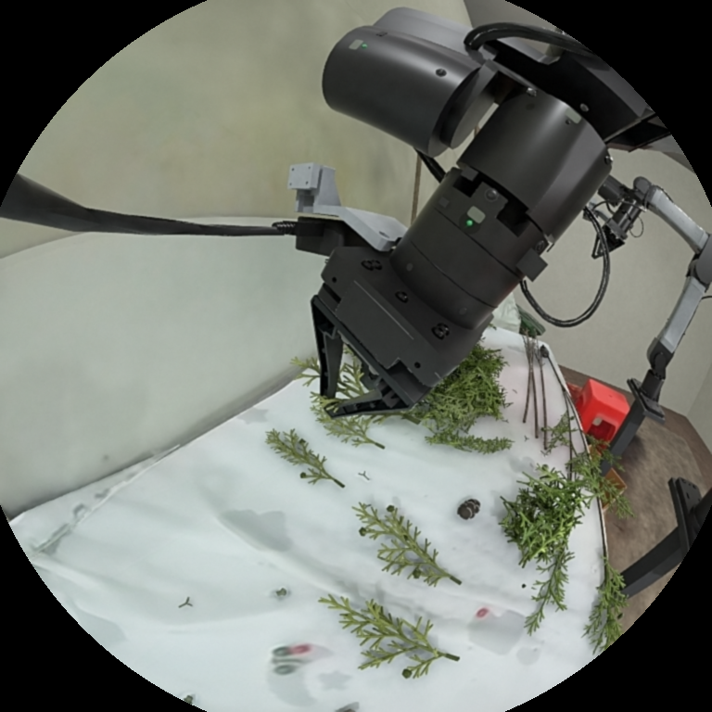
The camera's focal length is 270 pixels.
Which one is less deep in the scene, the bushy green sprig near (553, 537) or the surface at (108, 417)?
Answer:
The bushy green sprig near (553, 537).
Could you check if the surface at (303, 280) is closer to the camera than 80 centimetres? (yes/no)
Answer:
Yes.
Looking at this photo, what's the depth of the surface at (585, 497)?
Answer:
13.9 centimetres.
The surface at (413, 110) is how far from the camera?
Answer:
7.0 centimetres.
How far away from the viewer does the surface at (348, 273) sit?
Answer:
9.5 centimetres.
Please tell me the depth of the surface at (188, 425) as seen from the camera.
Answer:
26.5 centimetres.
How far does the surface at (546, 188) lie from the point of view of this shot?
Answer:
6.3 centimetres.
